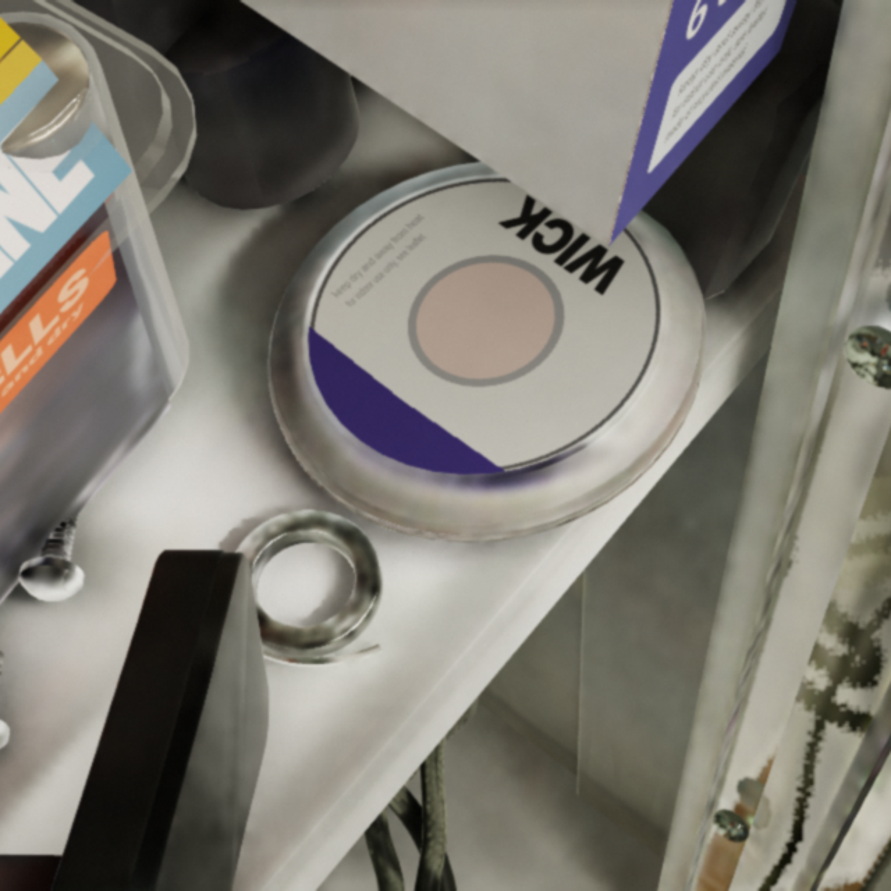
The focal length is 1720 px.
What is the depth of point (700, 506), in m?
0.29
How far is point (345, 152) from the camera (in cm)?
20.3
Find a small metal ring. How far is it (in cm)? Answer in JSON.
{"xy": [277, 533], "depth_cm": 17.9}
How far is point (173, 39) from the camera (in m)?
0.18
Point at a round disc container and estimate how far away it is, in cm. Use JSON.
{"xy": [575, 343], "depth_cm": 17.8}
